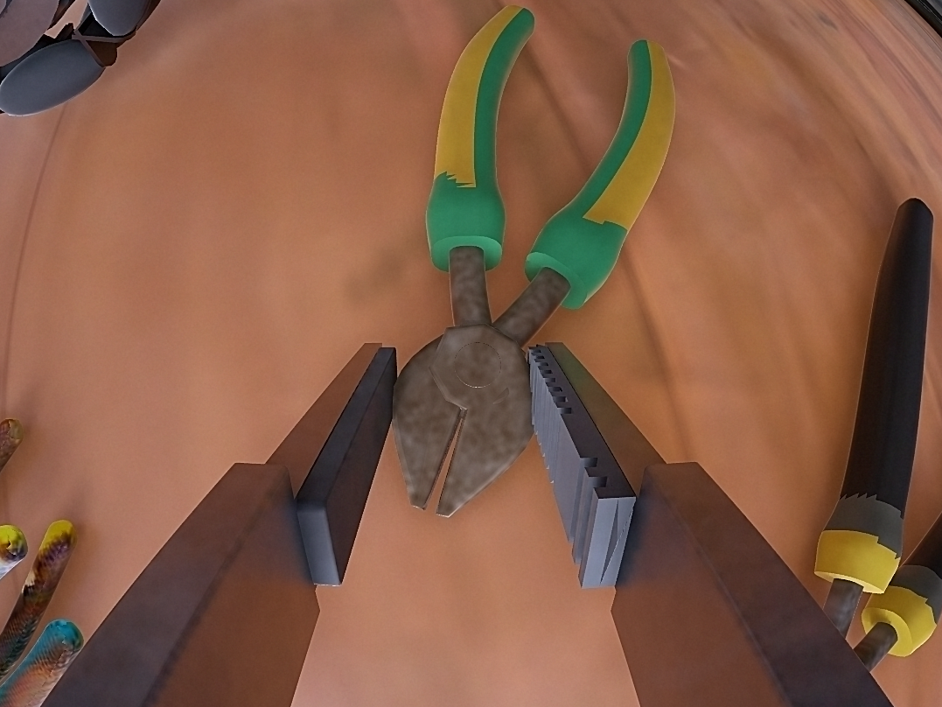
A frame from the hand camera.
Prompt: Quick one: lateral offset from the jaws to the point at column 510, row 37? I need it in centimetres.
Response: 1.4 centimetres to the right

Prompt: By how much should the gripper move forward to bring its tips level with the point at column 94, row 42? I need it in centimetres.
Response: approximately 4.4 centimetres

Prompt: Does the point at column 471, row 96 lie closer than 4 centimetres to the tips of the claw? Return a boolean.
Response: false

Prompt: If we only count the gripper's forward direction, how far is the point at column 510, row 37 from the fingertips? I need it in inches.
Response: approximately 2.1 inches

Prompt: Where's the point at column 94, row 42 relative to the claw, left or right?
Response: left

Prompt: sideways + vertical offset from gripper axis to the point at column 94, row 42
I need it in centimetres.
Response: 12.8 centimetres to the left, then 10.7 centimetres up

